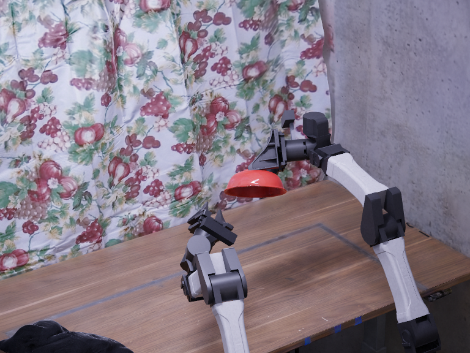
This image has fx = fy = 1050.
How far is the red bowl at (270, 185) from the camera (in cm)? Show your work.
True size ≈ 14.1 cm
Edges: (228, 182), (283, 184)
Size in the image = √((283 − 228)² + (184 − 182)²) = 55 px
Depth = focal length × true size ÷ size in the image = 1050 × 14.1 ÷ 55 = 269.2 cm
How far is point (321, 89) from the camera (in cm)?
338.8
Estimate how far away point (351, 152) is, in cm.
344.5
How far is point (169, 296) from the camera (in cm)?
290.6
